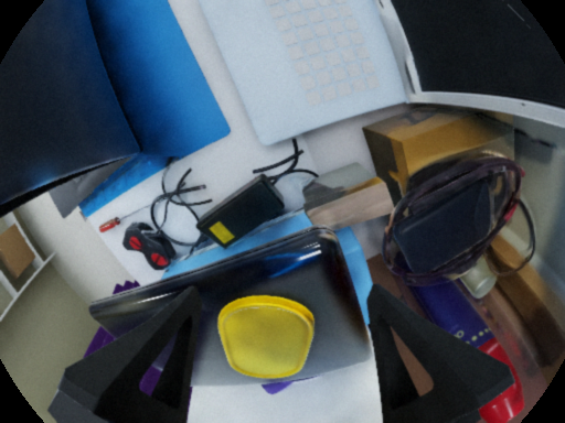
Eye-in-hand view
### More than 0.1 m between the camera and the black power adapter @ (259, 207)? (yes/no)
yes

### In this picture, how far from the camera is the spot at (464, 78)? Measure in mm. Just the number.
126

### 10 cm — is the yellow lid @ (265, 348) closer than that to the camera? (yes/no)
no

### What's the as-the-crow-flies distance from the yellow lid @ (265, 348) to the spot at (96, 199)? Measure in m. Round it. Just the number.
0.35

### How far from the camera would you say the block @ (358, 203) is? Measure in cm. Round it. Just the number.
20

